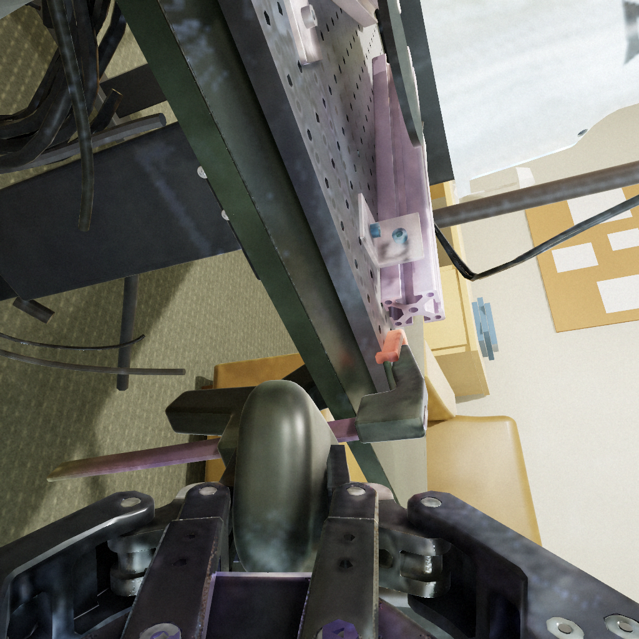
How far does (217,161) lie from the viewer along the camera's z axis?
18.8cm

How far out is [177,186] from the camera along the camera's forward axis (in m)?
0.278

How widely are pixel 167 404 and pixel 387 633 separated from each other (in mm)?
1253

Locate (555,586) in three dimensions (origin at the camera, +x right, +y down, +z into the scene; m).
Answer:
(0.043, 0.048, 0.087)

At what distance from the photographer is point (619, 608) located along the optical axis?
81 millimetres

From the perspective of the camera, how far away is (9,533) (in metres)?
0.813

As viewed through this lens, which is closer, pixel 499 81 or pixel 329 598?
pixel 329 598

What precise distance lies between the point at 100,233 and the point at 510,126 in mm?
261

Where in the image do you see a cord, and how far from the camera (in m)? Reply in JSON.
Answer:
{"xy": [87, 196], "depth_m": 0.226}

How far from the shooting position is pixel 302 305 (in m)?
0.226

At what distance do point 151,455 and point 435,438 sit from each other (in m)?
1.382

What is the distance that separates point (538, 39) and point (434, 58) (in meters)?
0.054

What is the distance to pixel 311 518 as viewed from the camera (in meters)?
0.128

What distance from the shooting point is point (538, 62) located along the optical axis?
25.6 cm

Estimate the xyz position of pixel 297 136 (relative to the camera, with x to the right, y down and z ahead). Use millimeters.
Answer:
(-10, -84, 219)

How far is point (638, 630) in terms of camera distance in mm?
76

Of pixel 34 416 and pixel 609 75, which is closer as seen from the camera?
pixel 609 75

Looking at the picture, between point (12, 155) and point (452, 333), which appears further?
point (452, 333)
